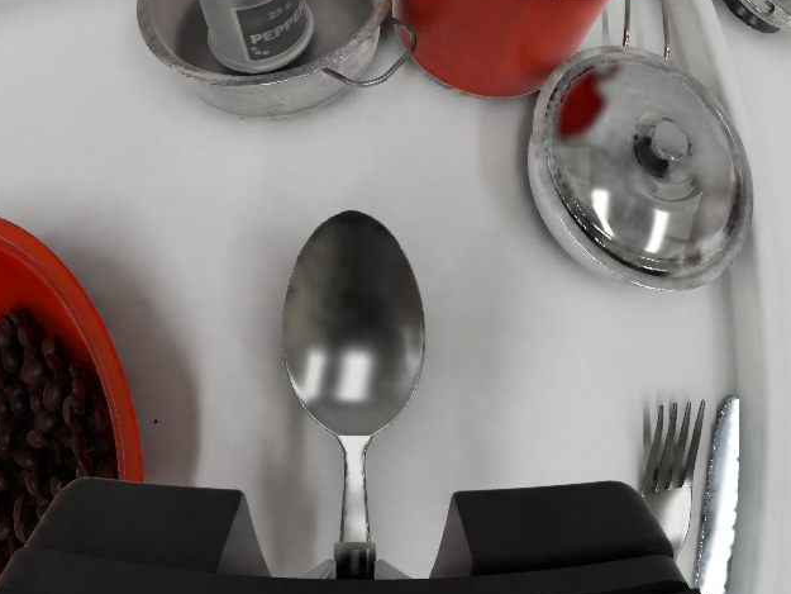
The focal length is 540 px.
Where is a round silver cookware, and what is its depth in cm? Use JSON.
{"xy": [624, 270], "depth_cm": 17.1}
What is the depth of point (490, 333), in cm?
19.6
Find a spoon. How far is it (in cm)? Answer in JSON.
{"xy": [336, 329], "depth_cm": 15.4}
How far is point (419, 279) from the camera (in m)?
0.20
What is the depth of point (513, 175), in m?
0.20
